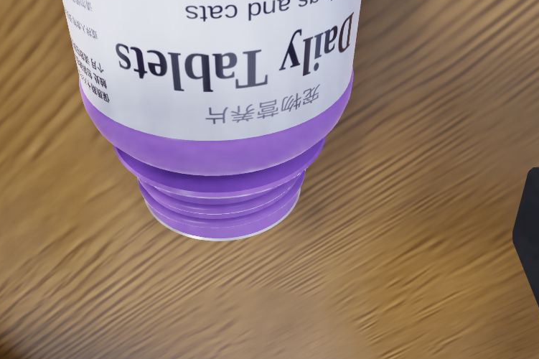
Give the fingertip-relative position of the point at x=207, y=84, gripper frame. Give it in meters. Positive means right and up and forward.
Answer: (-0.002, 0.019, 0.006)
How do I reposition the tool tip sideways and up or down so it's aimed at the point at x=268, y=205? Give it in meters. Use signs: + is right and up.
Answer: (0.009, -0.017)
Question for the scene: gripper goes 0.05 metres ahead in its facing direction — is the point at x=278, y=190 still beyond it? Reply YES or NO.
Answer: NO.
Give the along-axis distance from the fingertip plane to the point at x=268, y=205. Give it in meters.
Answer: 0.026
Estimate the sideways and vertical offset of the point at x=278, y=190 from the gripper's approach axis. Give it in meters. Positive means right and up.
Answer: (0.011, -0.013)
